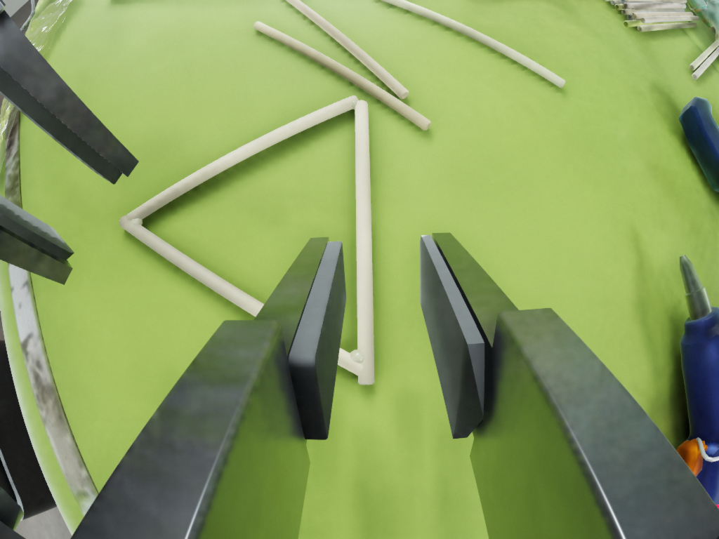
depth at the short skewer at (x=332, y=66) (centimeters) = 13
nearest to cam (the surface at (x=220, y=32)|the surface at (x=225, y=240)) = surface at (x=225, y=240)
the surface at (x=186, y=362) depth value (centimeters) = 10
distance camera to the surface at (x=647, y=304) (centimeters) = 10
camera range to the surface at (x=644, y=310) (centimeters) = 10
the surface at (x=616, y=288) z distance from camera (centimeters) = 11
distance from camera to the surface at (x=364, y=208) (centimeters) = 11
